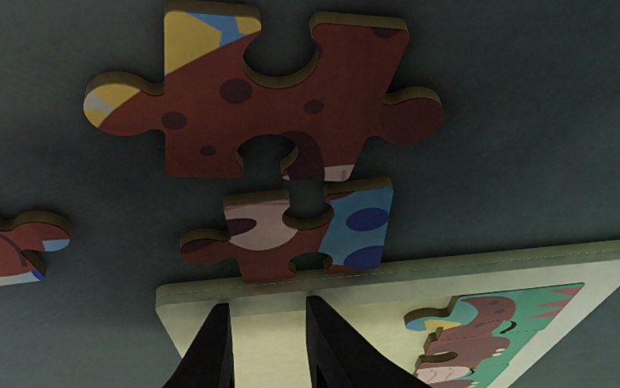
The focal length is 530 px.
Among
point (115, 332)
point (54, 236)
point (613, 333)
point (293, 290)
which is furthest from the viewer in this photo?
point (613, 333)

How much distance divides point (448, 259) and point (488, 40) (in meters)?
0.059

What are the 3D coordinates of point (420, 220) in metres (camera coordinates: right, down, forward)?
(0.022, 0.005, 0.108)

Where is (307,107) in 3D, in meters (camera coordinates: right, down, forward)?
(0.000, -0.012, 0.074)

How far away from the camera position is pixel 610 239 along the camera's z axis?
0.411 ft

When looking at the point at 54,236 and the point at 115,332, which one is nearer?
the point at 54,236

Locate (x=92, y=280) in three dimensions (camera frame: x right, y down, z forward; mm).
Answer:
(-47, 19, 111)

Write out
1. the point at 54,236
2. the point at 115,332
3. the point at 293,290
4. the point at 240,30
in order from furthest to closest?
1. the point at 115,332
2. the point at 293,290
3. the point at 54,236
4. the point at 240,30

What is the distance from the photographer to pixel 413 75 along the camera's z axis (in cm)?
7.6

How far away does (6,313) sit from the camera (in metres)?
0.119

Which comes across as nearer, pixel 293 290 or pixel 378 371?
pixel 378 371

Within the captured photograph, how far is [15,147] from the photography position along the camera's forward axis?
7.7 cm

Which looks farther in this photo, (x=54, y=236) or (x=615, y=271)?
(x=615, y=271)

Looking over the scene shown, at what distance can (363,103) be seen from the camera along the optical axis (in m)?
0.075

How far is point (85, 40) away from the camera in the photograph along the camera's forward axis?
0.064 m

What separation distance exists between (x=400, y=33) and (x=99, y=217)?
0.200 feet

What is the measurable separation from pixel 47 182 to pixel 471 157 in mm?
71

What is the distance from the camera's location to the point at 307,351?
118mm

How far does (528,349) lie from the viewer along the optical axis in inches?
6.54

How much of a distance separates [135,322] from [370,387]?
78mm

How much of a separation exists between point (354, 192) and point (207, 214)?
27 millimetres

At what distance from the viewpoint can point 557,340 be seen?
16.1cm

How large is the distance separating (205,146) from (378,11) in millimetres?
30
